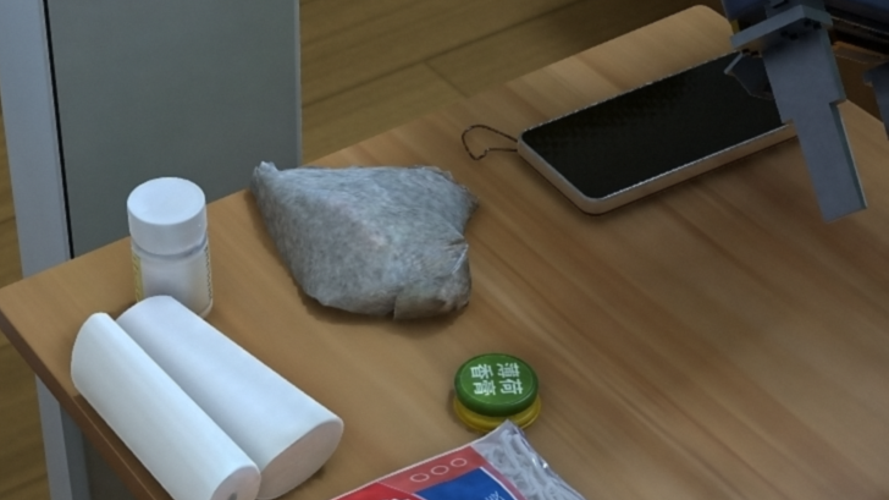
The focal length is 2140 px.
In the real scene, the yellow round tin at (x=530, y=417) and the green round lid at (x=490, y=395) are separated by 2.1 cm, point to point.
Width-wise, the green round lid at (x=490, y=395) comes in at 4.0 cm.
